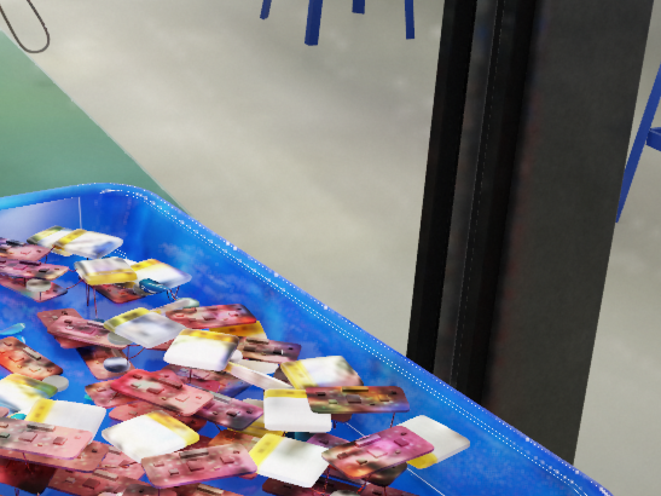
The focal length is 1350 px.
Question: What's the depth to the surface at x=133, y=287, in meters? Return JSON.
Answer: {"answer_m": 0.549}

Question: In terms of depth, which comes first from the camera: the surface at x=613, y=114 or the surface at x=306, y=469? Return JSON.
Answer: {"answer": "surface at x=306, y=469"}

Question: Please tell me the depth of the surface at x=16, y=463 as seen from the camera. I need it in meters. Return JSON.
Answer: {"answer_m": 0.424}

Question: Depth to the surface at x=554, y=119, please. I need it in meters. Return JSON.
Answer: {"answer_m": 0.953}

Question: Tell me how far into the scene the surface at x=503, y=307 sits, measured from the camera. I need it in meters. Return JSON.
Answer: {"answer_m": 0.999}

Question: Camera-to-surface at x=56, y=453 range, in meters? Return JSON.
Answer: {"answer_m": 0.397}

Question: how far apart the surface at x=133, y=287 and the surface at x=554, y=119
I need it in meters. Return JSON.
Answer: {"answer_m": 0.479}

